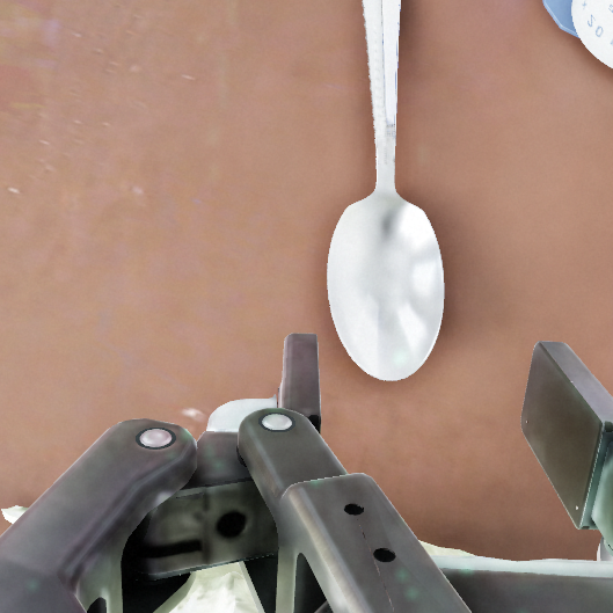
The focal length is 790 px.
(1) Depth of the point at (279, 274) from the viewer? Roughly is fine.
Solution: 0.23 m
(2) At what distance from the camera does the spoon seen at (380, 281) appear? Roughly is fine.
Solution: 0.23 m
(3) I need to know: is the point at (601, 283) over 0.2 m from the camera? Yes or no?
Solution: Yes
(4) The point at (1, 57) is how far from the camera? Roughly is fine.
Solution: 0.25 m
